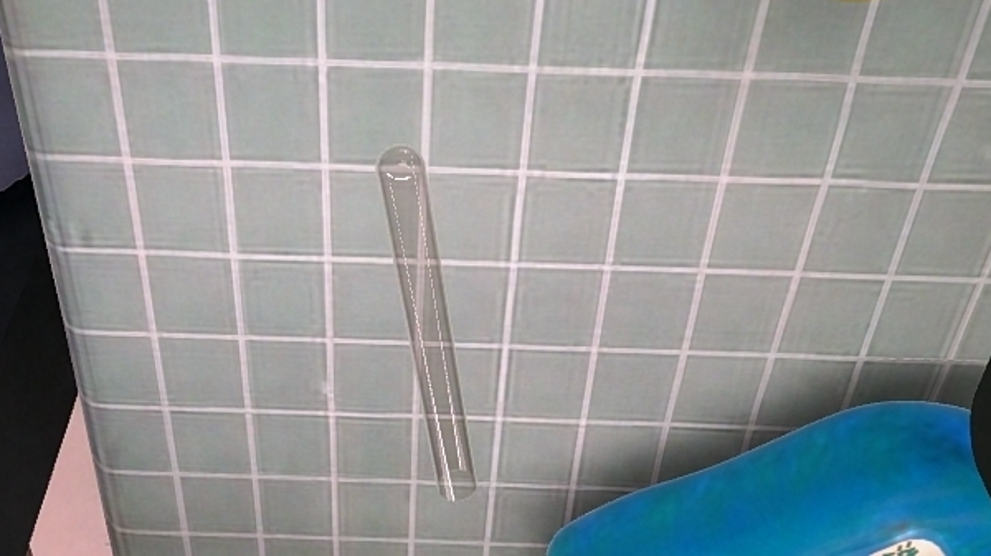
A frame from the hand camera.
Laterally, pixel x=202, y=249 lies away from the gripper tips by nine centimetres left.
The sideways correction needed to align the end effector with pixel x=983, y=165 is twenty-one centimetres right.
Measured at the fingertips, my distance to the glass test tube seen at x=422, y=329 is thirty-nine centimetres.
As far as I can tell, pixel x=202, y=249 is fifty centimetres from the camera.
